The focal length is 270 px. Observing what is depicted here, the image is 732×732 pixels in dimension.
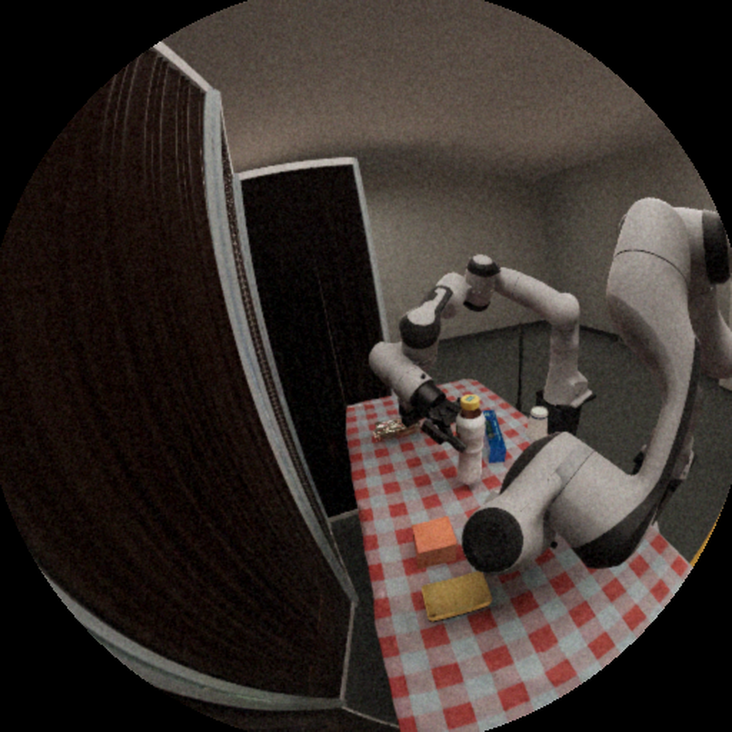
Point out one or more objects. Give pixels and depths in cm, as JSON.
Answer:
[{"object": "white bottle", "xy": [468, 433], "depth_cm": 49.8}, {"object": "orange block", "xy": [428, 551], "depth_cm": 37.2}, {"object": "yellow sponge", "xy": [451, 605], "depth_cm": 28.4}, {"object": "white paper cup", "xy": [538, 421], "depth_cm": 64.6}]

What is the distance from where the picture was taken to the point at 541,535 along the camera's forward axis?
18.8cm

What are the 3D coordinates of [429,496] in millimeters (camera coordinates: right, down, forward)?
(154, 317, 576)

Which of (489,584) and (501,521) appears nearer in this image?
(501,521)

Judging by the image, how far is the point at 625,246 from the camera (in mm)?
168

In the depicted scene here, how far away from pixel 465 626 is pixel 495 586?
0.093 metres

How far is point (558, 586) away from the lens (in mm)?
258

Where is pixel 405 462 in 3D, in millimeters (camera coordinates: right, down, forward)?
(113, 277, 720)

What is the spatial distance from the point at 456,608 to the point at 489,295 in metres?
0.886

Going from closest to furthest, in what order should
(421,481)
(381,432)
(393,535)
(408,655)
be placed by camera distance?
(408,655), (393,535), (421,481), (381,432)

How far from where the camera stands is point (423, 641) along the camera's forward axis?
0.811 ft

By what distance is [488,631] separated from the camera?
23.5 cm

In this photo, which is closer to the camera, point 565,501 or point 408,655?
point 565,501

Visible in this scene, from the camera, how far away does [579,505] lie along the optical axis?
6.51 inches

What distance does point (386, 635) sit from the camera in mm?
270

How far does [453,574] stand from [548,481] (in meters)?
0.318

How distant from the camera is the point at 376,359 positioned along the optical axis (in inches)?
26.02

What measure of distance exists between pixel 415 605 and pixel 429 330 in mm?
564
